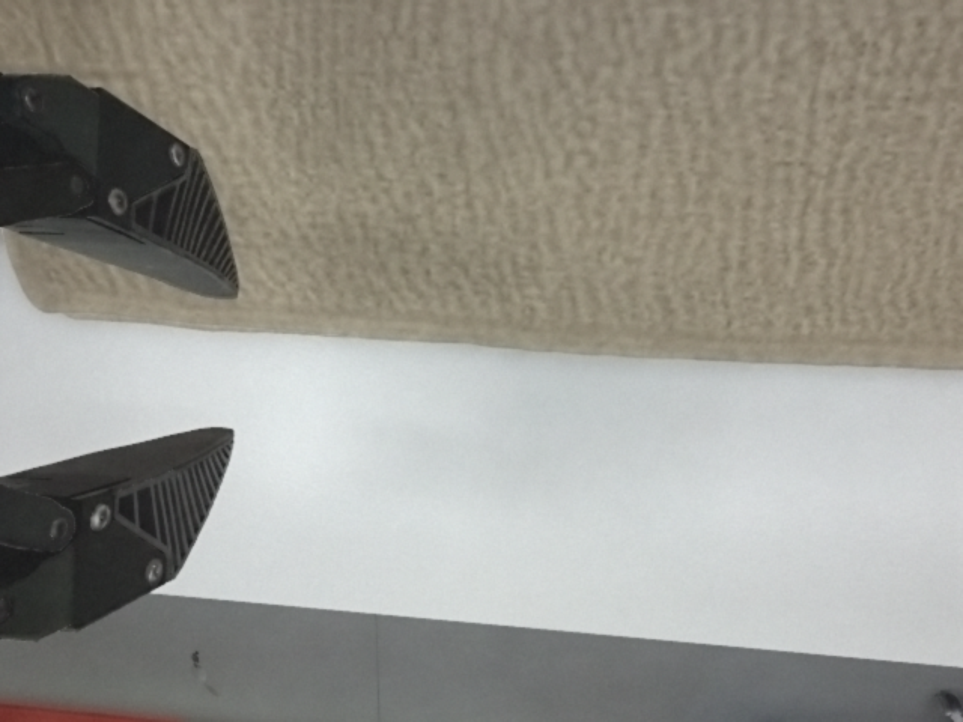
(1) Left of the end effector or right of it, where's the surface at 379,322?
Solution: Relative to the gripper, the surface at 379,322 is on the right.
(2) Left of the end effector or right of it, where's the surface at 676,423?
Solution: Relative to the gripper, the surface at 676,423 is on the right.
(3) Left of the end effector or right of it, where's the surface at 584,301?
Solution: Relative to the gripper, the surface at 584,301 is on the right.
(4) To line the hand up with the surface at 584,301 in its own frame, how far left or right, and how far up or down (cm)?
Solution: In the end effector's frame, pointing the fingers straight at the surface at 584,301 calls for a shift of 11.6 centimetres right and 2.3 centimetres up.
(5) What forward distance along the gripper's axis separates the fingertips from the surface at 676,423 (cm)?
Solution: The forward offset of the surface at 676,423 from the gripper's fingertips along the gripper's pointing direction is 7.0 centimetres.
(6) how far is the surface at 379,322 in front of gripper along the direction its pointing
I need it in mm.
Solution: In the pointing direction, the distance still to close between the jaws and the surface at 379,322 is 45 millimetres.
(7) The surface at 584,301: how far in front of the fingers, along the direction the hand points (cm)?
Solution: The axial distance from the jaws to the surface at 584,301 is 4.0 centimetres.
